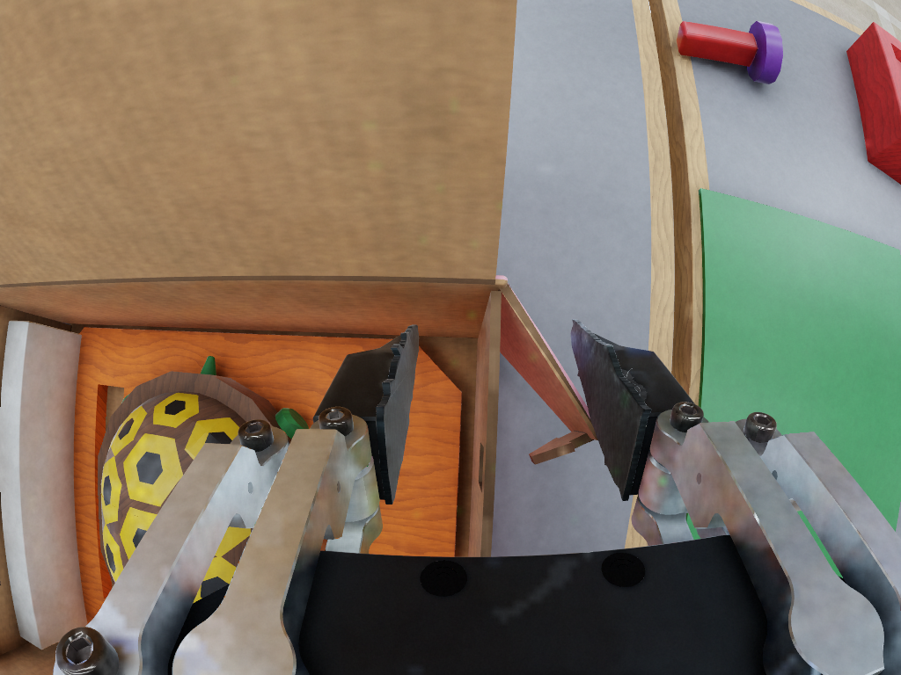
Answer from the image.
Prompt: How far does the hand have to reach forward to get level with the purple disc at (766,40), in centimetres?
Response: 11.2

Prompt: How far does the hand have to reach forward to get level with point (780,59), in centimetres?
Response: 11.0

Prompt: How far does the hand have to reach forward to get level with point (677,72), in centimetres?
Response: 13.8

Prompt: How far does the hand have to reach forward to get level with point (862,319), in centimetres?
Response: 5.8

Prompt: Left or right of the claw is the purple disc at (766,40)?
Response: right

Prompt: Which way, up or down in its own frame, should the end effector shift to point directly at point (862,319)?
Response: down

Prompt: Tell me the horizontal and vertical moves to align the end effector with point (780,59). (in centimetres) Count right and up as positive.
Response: 16.9, 12.4

